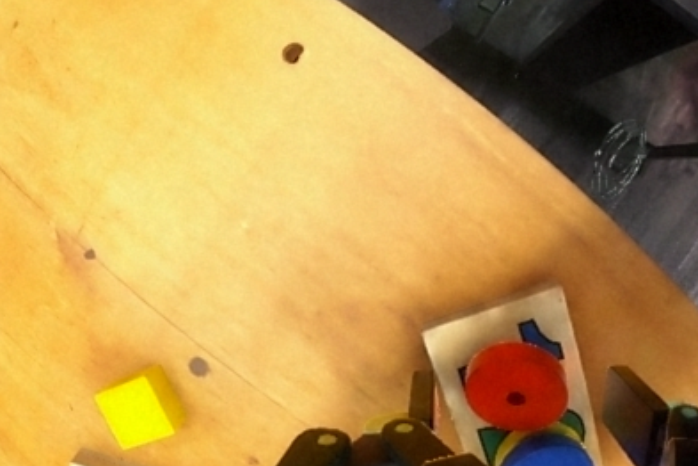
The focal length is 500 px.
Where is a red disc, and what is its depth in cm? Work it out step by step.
Location: (526, 390)
Endpoints: (465, 386), (567, 386)
Size in the image = 567 - 465 = 102 px
Actual size ≈ 3.5 cm
Distance = focal length × actual size / size in the image = 500 × 3.5 / 102 = 17.2 cm
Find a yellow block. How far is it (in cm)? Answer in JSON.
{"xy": [148, 395], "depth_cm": 18.1}
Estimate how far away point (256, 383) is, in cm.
19.7
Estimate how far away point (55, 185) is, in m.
0.17
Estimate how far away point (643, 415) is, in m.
0.13
